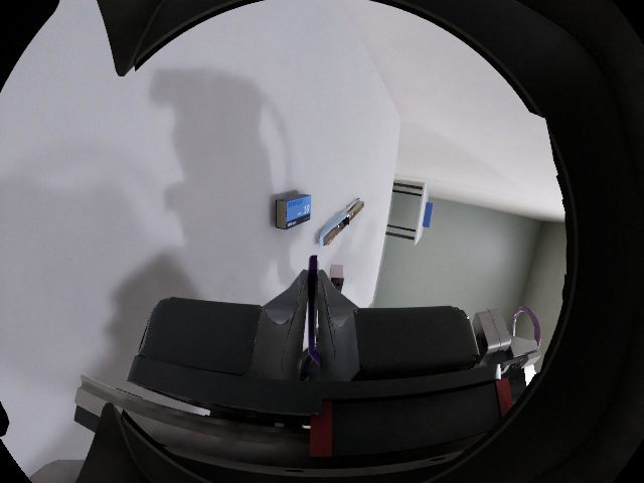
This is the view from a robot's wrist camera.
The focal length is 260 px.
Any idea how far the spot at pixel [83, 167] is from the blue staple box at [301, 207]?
0.208 metres

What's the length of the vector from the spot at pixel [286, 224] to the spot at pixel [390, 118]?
0.532 metres

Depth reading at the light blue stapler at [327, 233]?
0.357 metres

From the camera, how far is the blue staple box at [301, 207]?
0.271 metres

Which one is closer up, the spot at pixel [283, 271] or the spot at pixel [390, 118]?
The spot at pixel [283, 271]

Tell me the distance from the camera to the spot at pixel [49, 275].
0.078 metres

